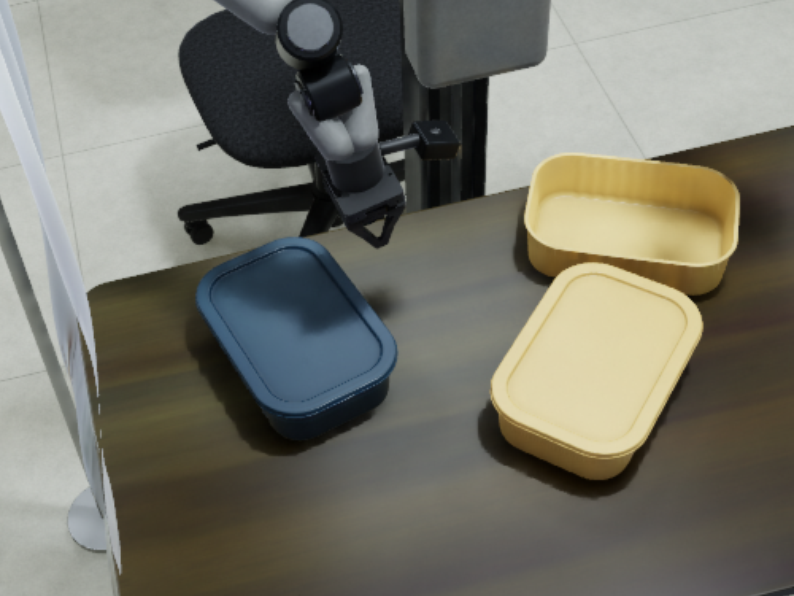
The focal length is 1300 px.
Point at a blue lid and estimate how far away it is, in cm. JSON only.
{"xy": [272, 304], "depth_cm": 150.4}
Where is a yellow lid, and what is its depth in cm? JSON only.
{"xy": [608, 336], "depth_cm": 143.1}
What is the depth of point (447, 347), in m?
1.523
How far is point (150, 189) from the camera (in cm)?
281.1
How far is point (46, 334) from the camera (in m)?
1.888
